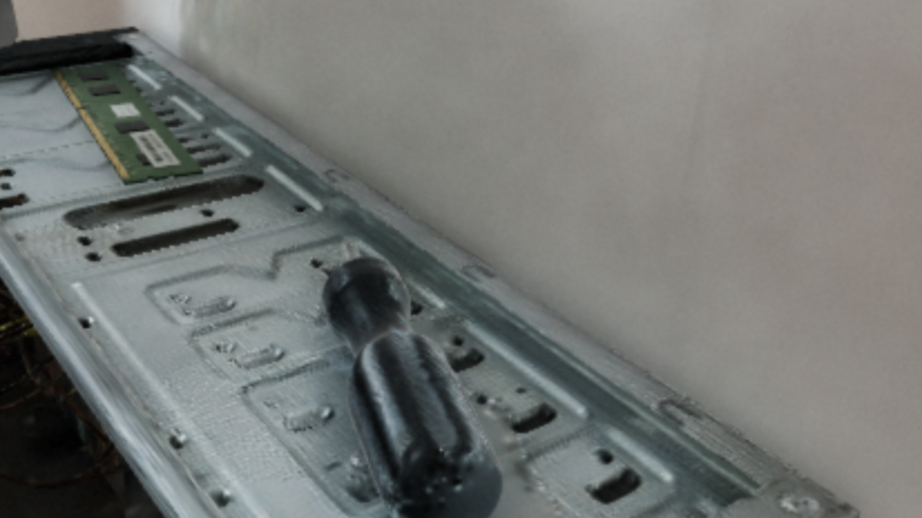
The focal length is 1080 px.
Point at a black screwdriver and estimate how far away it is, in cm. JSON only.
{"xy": [367, 309], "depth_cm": 29.0}
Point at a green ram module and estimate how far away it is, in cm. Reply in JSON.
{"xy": [141, 132], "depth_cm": 43.9}
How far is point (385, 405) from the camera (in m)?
0.25
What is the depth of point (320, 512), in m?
0.25
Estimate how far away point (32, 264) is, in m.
0.33
